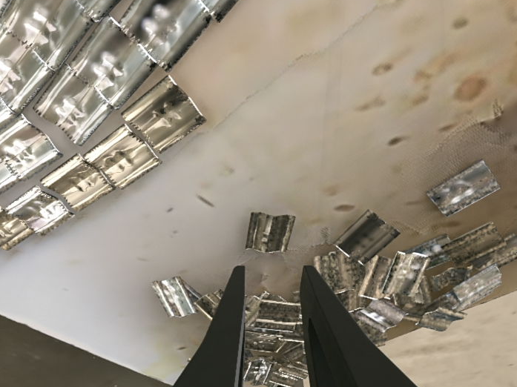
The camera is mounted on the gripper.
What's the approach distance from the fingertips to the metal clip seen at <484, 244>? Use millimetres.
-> 12 mm
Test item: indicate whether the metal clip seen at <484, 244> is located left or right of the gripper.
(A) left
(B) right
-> (B)
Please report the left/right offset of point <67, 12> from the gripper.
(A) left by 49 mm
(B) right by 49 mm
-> (A)
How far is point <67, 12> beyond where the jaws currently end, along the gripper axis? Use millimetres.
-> 14 mm
